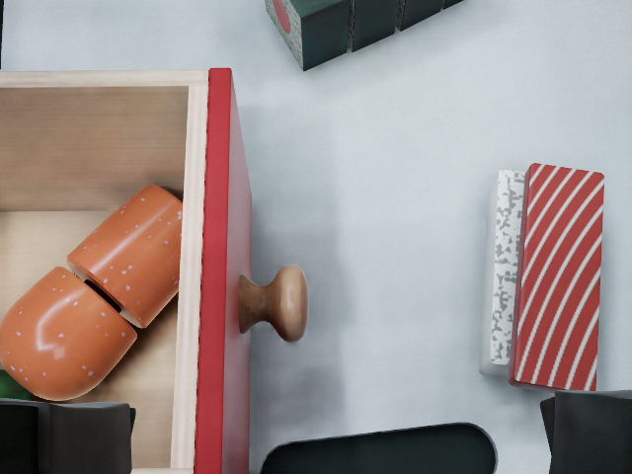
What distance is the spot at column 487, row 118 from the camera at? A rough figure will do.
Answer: ~30 cm
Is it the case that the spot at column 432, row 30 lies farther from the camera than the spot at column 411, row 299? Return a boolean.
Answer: True
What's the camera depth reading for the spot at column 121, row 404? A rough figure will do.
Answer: ~11 cm
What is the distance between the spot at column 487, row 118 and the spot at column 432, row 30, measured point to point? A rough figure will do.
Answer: ~5 cm
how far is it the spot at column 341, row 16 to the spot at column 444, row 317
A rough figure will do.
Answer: ~12 cm
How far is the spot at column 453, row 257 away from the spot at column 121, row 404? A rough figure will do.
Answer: ~19 cm
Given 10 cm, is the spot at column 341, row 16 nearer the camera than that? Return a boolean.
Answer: False
